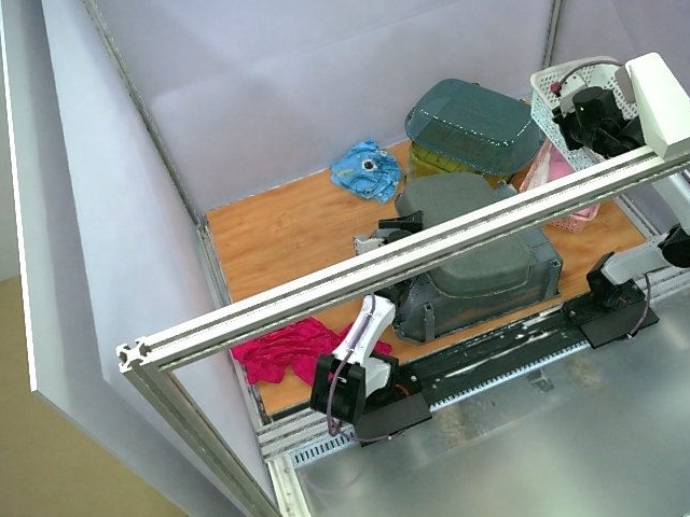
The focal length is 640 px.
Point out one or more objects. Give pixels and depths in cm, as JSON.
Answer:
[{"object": "blue printed cloth", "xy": [360, 163], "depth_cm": 195.2}, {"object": "teal translucent container", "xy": [472, 113], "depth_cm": 171.9}]

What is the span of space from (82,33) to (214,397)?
0.778m

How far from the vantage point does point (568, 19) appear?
72.74 inches

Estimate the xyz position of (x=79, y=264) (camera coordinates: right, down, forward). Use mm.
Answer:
(-358, 8, 853)

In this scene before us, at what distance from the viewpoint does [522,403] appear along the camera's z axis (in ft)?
4.925

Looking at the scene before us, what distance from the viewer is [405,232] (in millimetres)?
1344

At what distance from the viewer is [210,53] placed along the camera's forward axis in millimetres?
1583

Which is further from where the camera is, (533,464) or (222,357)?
(222,357)

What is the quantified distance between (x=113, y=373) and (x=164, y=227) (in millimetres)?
809

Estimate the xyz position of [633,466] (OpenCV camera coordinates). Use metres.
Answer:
(0.624, 0.452, 1.393)

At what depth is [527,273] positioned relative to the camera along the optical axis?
1.480 meters

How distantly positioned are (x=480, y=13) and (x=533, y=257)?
74.2 centimetres

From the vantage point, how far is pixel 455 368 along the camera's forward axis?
5.151 ft

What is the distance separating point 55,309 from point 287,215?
1.238 metres

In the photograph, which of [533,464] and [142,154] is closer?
[533,464]

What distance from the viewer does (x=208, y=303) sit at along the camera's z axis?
1.696 meters

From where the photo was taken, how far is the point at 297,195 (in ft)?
6.415

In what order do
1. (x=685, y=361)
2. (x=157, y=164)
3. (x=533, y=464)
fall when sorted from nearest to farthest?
1. (x=533, y=464)
2. (x=685, y=361)
3. (x=157, y=164)
